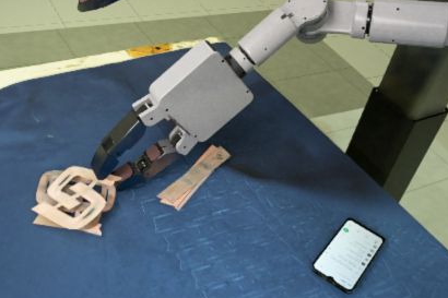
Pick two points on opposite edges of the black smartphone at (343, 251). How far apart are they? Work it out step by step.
Real span ≈ 7.8 cm
Edges: (328, 242), (369, 268)
Span in pixels = √((369 − 328)² + (268 − 242)²) = 49 px
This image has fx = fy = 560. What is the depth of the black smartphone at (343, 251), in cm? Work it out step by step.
Distance = focal length × real span / span in pixels = 560 × 7.8 / 49 = 89.1 cm
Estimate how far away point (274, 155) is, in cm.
114.0
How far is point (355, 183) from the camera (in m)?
1.114
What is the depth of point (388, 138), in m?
1.340
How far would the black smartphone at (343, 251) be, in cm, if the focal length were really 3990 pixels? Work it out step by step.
Distance = focal length × real span / span in pixels = 3990 × 7.8 / 49 = 635.1 cm
